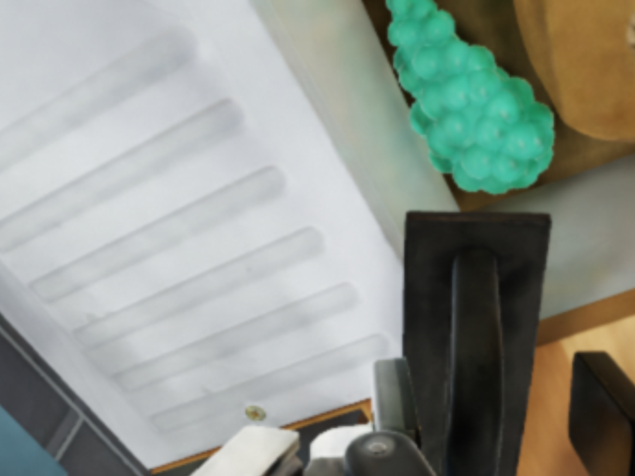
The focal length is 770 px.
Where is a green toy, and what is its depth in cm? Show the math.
Pixel: (455, 85)
Endpoints: (396, 51), (538, 175)
Span in the image = √((538 − 396)² + (175 − 51)²) = 189 px
Physical span ≈ 6.1 cm
Distance = focal length × physical span ÷ span in the image = 770 × 6.1 ÷ 189 = 24.9 cm
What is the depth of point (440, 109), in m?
0.243
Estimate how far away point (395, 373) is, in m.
0.156
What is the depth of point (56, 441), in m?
0.229
